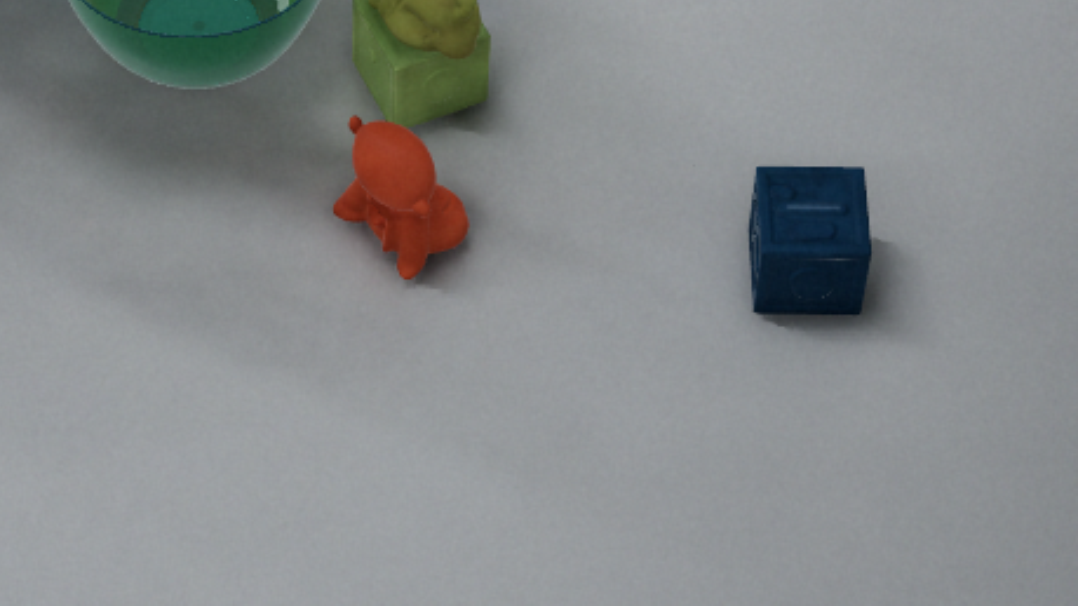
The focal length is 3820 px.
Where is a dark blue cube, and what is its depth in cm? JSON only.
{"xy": [792, 221], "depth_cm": 188.8}
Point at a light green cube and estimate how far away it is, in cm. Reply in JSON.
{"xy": [393, 76], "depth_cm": 195.6}
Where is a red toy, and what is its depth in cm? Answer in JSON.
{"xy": [433, 212], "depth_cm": 192.3}
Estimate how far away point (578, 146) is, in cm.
198.5
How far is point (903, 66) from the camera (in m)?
2.017
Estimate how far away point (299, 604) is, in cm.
181.3
